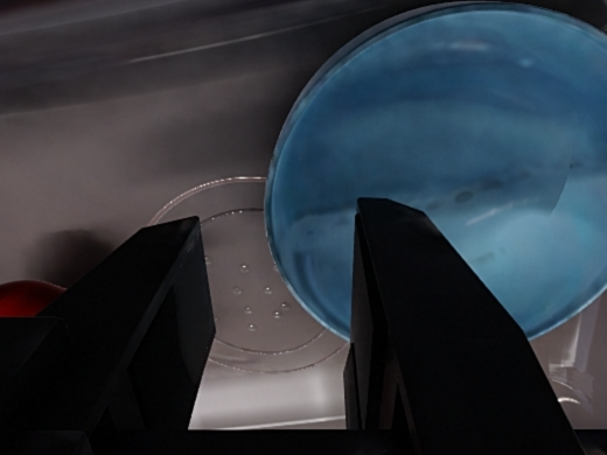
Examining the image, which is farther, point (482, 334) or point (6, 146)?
point (6, 146)

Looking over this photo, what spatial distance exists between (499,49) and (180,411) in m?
0.090

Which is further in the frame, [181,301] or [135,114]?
[135,114]

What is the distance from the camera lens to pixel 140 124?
0.362 ft

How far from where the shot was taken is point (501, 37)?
3.39 inches

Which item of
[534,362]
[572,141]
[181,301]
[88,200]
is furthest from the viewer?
[88,200]

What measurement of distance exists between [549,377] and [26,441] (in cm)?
16.2

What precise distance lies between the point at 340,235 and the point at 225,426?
0.100 m

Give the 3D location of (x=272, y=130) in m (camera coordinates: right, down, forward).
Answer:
(-0.008, -0.024, 0.110)

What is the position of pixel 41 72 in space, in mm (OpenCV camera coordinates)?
(-61, -36, 103)

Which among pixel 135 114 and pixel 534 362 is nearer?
pixel 534 362

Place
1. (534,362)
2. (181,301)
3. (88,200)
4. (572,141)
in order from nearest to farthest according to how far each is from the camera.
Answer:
(534,362), (181,301), (572,141), (88,200)

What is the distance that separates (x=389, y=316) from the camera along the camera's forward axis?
0.048m

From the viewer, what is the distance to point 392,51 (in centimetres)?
8.9

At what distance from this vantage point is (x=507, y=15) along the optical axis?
76mm

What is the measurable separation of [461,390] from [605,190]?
80 mm

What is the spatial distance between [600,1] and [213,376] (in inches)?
5.99

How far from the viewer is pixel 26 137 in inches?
4.44

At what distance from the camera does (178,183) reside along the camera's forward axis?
0.118m

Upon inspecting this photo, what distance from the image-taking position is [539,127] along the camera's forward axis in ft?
0.328

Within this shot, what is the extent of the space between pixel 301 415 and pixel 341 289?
7.6cm

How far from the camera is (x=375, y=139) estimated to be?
107 millimetres

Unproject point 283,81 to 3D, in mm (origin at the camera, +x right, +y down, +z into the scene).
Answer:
(-5, -35, 104)
